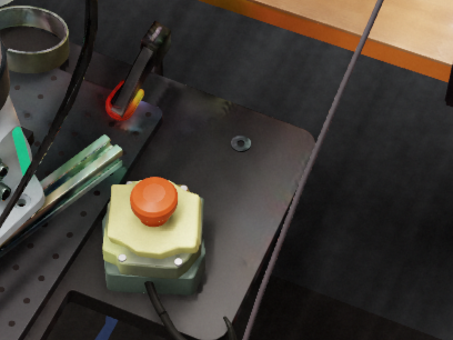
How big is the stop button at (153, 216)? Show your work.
Physical span ≈ 9.3 cm
Edges: (153, 176), (153, 283)
Span in the image = 283 − 176 = 107 px
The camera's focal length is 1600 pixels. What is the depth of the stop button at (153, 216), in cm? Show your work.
Distance = focal length × physical span / span in the image = 1600 × 9.3 / 107 = 139.1 cm
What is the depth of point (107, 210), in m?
1.393
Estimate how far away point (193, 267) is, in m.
1.375
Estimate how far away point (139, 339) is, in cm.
233.1
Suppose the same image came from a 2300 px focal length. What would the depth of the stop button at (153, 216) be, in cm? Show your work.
Distance = focal length × physical span / span in the image = 2300 × 9.3 / 107 = 199.9 cm
